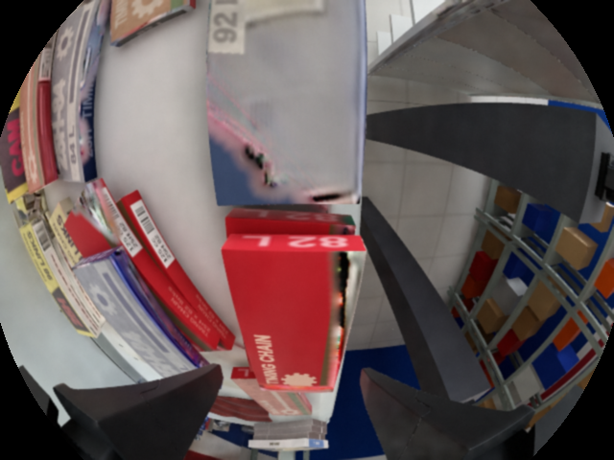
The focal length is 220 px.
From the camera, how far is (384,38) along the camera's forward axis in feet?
3.327

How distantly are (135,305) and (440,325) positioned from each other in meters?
0.751

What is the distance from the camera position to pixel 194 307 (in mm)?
128

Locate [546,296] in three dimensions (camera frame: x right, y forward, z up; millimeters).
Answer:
(1709, 848, -476)

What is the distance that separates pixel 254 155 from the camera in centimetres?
7.5

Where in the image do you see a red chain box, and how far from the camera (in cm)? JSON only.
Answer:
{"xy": [315, 284], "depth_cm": 9.0}

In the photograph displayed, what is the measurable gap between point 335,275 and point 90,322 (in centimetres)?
26.8

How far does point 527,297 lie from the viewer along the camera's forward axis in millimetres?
1012

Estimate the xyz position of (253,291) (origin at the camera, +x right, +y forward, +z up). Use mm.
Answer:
(-23, 93, -27)

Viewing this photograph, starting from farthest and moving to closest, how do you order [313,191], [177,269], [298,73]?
[177,269] > [313,191] > [298,73]

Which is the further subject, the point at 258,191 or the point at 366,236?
the point at 366,236

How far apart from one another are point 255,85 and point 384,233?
1168mm

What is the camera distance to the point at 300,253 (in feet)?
0.275

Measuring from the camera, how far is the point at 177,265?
0.126 metres

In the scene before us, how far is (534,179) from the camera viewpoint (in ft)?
0.630

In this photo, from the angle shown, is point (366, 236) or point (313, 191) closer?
point (313, 191)

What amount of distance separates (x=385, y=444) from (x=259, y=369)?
3.75 inches

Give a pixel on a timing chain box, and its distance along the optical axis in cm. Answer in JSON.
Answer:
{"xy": [72, 162], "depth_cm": 8.2}

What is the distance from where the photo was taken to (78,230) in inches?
3.47
